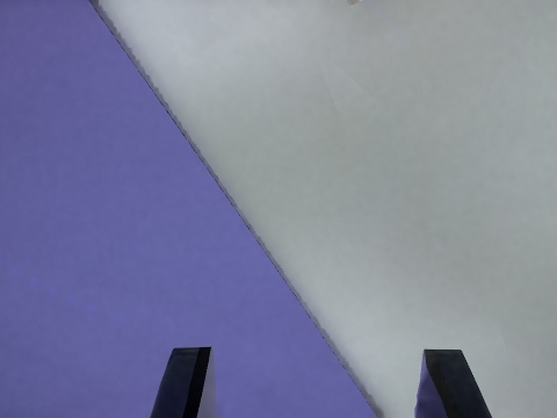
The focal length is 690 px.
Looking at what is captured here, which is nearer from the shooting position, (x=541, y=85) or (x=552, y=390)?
(x=541, y=85)

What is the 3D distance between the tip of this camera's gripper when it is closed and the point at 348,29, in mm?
102

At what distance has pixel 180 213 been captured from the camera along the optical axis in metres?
0.217

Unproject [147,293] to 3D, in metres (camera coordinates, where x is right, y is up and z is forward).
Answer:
(-0.045, -0.029, 0.238)

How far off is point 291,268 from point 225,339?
0.132 feet

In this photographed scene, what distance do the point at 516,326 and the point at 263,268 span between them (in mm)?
111

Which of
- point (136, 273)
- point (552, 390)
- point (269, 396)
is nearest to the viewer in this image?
point (136, 273)

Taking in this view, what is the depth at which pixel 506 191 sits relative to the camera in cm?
22.8

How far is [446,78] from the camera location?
199mm

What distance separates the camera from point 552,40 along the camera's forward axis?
19.5 cm

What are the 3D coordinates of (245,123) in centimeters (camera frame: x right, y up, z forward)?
(-1.0, 2.5, 20.1)

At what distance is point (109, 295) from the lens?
23.6 centimetres

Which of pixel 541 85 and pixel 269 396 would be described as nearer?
pixel 541 85

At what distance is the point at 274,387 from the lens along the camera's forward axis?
27.7cm

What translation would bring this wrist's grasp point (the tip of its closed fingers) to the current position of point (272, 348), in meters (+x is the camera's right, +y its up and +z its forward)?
(-0.008, -0.020, 0.137)

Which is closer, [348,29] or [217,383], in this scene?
[348,29]

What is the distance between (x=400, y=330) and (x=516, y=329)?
0.049 meters

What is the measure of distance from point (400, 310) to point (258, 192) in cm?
8.1

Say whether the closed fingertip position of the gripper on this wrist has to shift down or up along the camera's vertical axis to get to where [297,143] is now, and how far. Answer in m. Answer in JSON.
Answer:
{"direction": "up", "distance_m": 0.053}

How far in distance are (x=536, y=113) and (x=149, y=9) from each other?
0.390 ft

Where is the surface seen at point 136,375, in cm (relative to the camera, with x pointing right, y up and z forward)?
(-5.4, -6.4, 26.5)

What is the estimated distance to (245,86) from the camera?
0.635ft

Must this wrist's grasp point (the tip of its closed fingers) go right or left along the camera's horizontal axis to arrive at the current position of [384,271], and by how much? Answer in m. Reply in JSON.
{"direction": "right", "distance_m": 0.032}

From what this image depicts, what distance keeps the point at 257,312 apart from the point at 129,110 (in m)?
0.092

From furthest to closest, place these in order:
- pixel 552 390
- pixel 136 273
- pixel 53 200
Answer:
pixel 552 390, pixel 136 273, pixel 53 200

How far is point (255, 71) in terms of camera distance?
0.627 feet

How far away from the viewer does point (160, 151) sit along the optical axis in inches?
7.95
